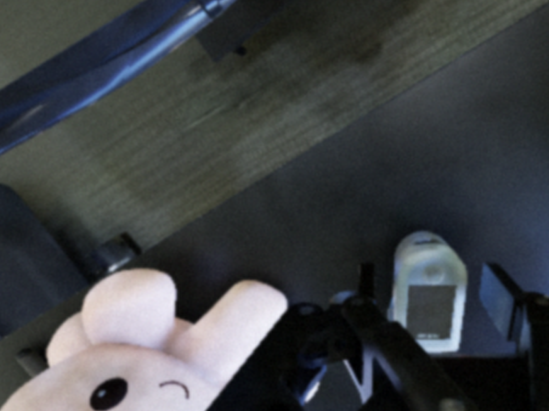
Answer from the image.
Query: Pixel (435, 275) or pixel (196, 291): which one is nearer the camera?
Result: Pixel (435, 275).
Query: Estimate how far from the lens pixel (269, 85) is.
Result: Approx. 89.8 cm.
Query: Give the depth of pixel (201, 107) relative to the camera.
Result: Approx. 96.4 cm.
